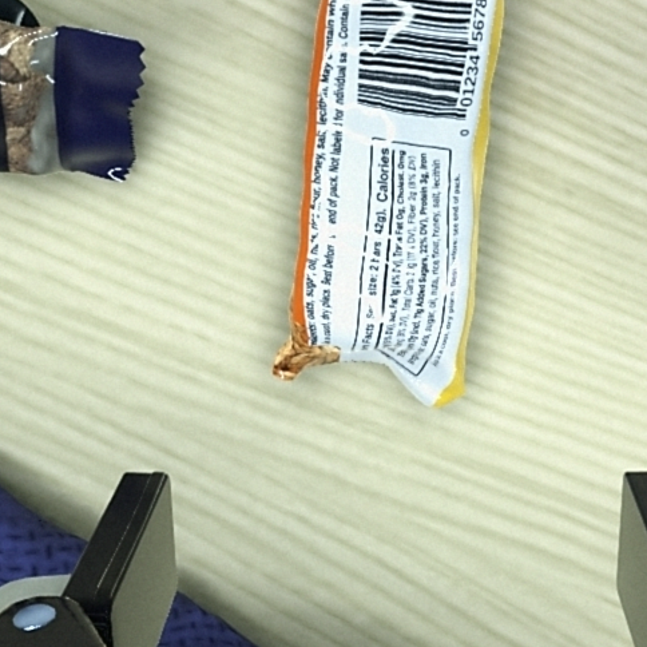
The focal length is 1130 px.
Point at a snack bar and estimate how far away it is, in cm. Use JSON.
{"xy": [70, 118], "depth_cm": 25.0}
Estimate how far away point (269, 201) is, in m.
0.275
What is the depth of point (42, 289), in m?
0.281
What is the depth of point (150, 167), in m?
0.272
